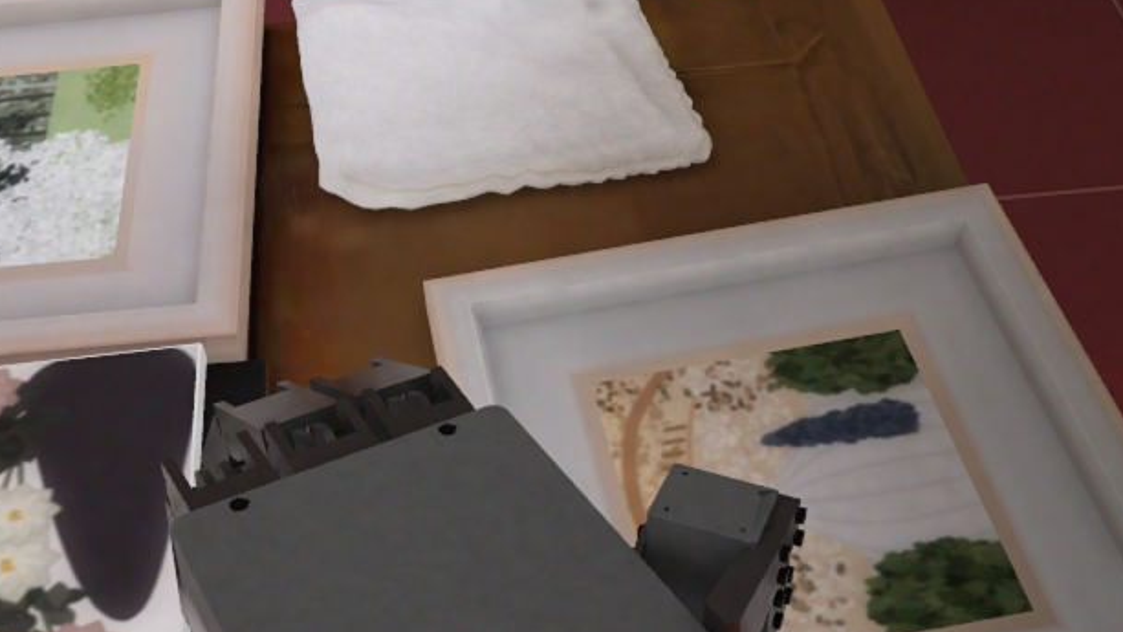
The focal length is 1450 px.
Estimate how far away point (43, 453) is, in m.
0.574
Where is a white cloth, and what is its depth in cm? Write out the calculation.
Pixel: (552, 50)
Endpoints: (309, 107), (663, 56)
Apparent span = √((663 − 309)² + (107 − 56)²) = 358 px
Actual span ≈ 18.5 cm
Depth = focal length × actual span / apparent span = 1450 × 18.5 / 358 = 74.9 cm
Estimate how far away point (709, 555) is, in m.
0.339
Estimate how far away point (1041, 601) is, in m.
0.531
